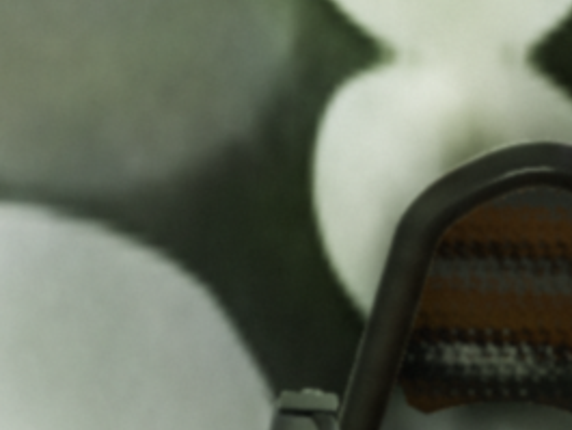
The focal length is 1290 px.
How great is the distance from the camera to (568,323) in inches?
7.80

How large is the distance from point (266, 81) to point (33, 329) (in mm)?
55

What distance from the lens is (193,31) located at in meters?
0.210

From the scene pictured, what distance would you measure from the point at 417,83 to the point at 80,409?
77mm

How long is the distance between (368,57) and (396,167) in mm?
23

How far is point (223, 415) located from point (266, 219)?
32 mm

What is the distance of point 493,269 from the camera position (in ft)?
0.641

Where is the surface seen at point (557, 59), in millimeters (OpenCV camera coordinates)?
(44, -25, 205)

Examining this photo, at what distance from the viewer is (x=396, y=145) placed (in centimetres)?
20.6

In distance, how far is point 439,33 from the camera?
21.5 cm

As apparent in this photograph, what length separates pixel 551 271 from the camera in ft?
0.639

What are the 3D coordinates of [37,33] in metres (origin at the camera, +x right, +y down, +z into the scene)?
(-0.040, -0.029, 0.211)

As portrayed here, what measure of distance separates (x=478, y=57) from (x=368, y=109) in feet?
0.068

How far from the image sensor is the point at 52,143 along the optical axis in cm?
20.6

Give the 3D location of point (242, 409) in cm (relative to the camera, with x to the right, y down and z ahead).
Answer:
(-0.7, 3.1, 20.9)

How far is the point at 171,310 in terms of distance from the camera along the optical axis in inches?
8.12

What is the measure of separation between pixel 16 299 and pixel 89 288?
0.041 ft

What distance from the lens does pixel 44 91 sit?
0.681ft
